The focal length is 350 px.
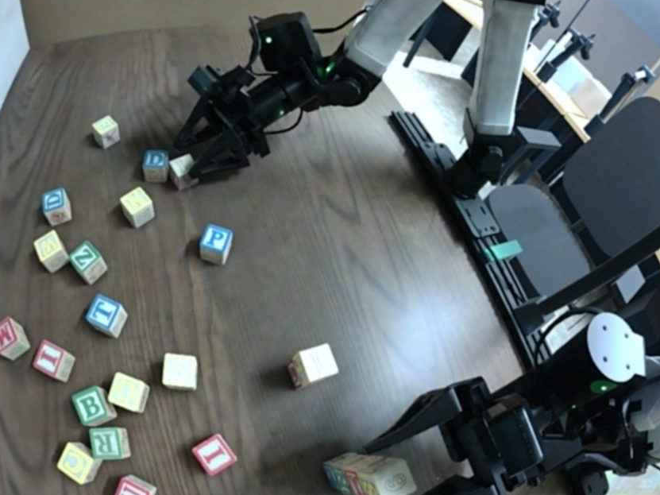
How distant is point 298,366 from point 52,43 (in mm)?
830

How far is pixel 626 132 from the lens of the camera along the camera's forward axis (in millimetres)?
888

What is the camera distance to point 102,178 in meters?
0.396

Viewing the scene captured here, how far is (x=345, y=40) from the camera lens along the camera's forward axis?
38.3cm

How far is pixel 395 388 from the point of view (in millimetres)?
380

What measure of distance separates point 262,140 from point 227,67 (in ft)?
1.023

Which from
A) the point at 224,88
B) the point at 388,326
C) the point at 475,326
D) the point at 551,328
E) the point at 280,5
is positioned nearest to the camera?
the point at 551,328

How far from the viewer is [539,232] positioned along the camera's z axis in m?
1.080

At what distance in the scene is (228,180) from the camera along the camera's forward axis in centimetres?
45.7

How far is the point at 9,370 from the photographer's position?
24.4cm

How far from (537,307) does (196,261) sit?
474mm

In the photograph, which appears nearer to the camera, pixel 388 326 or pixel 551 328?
pixel 551 328

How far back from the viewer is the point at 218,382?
32.6 cm

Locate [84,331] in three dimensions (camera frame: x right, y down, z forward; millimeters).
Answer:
(-263, 90, 301)

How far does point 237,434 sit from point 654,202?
138.1 cm

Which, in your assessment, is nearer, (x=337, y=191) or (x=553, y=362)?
(x=553, y=362)

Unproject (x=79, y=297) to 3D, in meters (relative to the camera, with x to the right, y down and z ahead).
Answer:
(-0.279, 0.056, 0.315)

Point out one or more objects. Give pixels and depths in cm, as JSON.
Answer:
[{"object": "yellow block", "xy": [77, 459], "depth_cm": 21.4}]
